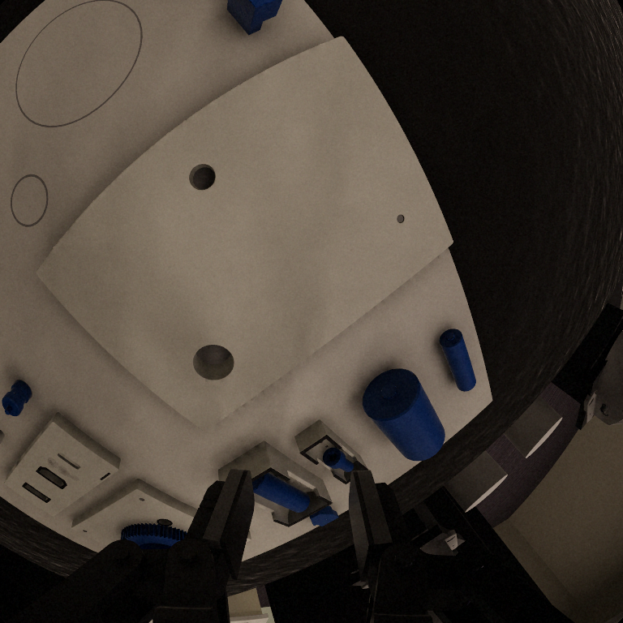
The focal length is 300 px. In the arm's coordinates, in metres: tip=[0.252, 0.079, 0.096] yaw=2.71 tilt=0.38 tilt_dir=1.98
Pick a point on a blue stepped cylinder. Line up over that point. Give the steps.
Blue stepped cylinder: pixel (332, 453)
Going straight down, the gripper lands at: (269, 398)
Gap right in the image ≈ 0.034 m
Gap up in the image ≈ -0.048 m
Image right, in the arm's axes = (cos(yaw), sin(yaw)) = (cos(2.71), sin(2.71)) = (-0.908, 0.418)
Image up, in the arm's axes = (-sin(yaw), cos(yaw)) = (-0.418, -0.908)
Move = gap right × image right + gap up × image up = 0.034 × (-0.908, 0.418) + (-0.048) × (-0.418, -0.908) = (-0.011, 0.058) m
New position = tip + move = (0.252, 0.079) + (-0.011, 0.058) = (0.241, 0.137) m
Distance to move = √((-0.011)² + 0.058²) = 0.059 m
Already lined up (within 0.02 m)? 0.059 ≥ 0.02, so no
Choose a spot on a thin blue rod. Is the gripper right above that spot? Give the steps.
Thin blue rod: pixel (453, 342)
Going straight down, the gripper lands at: (269, 398)
Gap right in the image ≈ 0.102 m
Gap up in the image ≈ 0.022 m
Image right, in the arm's axes = (cos(yaw), sin(yaw)) = (cos(2.71), sin(2.71)) = (-0.908, 0.418)
Image up, in the arm's axes = (-sin(yaw), cos(yaw)) = (-0.418, -0.908)
Move = gap right × image right + gap up × image up = 0.102 × (-0.908, 0.418) + 0.022 × (-0.418, -0.908) = (-0.102, 0.023) m
New position = tip + move = (0.252, 0.079) + (-0.102, 0.023) = (0.150, 0.102) m
Distance to move = √((-0.102)² + 0.023²) = 0.105 m
Lined up (within 0.02 m)? 0.105 ≥ 0.02, so no
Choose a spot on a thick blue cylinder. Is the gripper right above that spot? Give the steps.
Thick blue cylinder: pixel (422, 434)
Going straight down, the gripper lands at: (269, 398)
Gap right in the image ≈ 0.076 m
Gap up in the image ≈ -0.020 m
Image right, in the arm's axes = (cos(yaw), sin(yaw)) = (cos(2.71), sin(2.71)) = (-0.908, 0.418)
Image up, in the arm's axes = (-sin(yaw), cos(yaw)) = (-0.418, -0.908)
Move = gap right × image right + gap up × image up = 0.076 × (-0.908, 0.418) + (-0.020) × (-0.418, -0.908) = (-0.061, 0.050) m
New position = tip + move = (0.252, 0.079) + (-0.061, 0.050) = (0.191, 0.129) m
Distance to move = √((-0.061)² + 0.050²) = 0.079 m
Lined up (within 0.02 m)? 0.079 ≥ 0.02, so no
